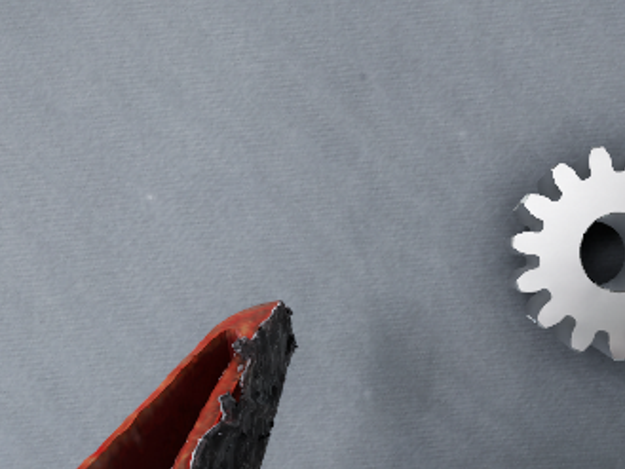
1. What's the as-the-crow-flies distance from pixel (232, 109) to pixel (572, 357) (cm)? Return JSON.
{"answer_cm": 9.9}
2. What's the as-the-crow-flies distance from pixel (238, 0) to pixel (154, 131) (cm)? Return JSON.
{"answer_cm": 3.6}
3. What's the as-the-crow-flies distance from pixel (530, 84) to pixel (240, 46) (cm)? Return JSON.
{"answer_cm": 6.9}
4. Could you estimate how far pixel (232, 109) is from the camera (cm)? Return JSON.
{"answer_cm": 15.9}
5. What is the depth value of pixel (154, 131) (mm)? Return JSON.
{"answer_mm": 163}
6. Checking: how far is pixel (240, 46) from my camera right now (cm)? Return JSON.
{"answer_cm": 15.9}
